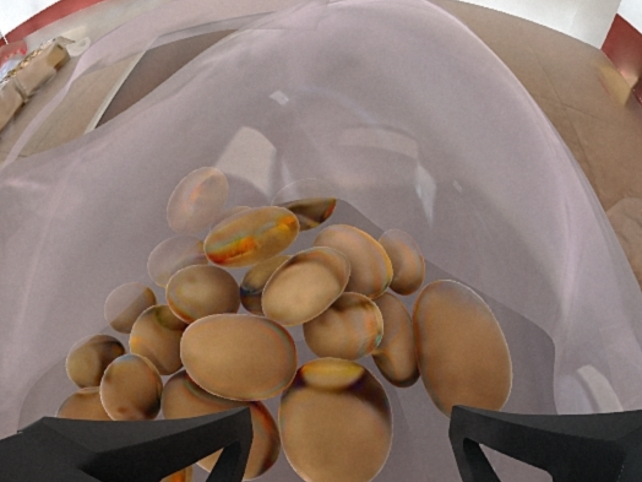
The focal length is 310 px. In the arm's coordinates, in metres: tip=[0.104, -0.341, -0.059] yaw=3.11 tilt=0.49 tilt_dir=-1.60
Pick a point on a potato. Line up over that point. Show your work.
Potato: pixel (354, 318)
Going straight down, the gripper lands at: (349, 419)
Gap right in the picture ≈ 0.003 m
Gap up in the picture ≈ 0.052 m
Picture right, in the arm's axes = (cos(yaw), sin(yaw)) = (cos(3.11), sin(3.11)) = (-1.000, 0.032)
Picture up, in the arm's axes = (-sin(yaw), cos(yaw)) = (-0.032, -1.000)
Move = gap right × picture right + gap up × picture up = 0.003 × (-1.000, 0.032) + 0.052 × (-0.032, -1.000) = (-0.005, -0.052) m
New position = tip + move = (0.104, -0.341) + (-0.005, -0.052) = (0.099, -0.393) m
Length of the move = √((-0.005)² + (-0.052)²) = 0.052 m
Lined up before the move (within 0.02 m)? 0.052 ≥ 0.02, so no
